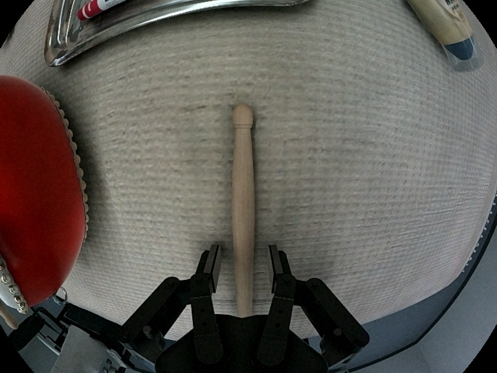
Which horizontal and vertical shift centers the end effector on the point at (270, 133)?
right 0.020 m, then up 0.099 m
Estimate how much forward motion is left before the fingertips draw level with the point at (270, 133).
0.011 m
By how much should the gripper move forward to bring its tips level with the point at (313, 78)?
0.010 m
fingertips to the point at (283, 93), forward component along the approach axis only?
0.010 m
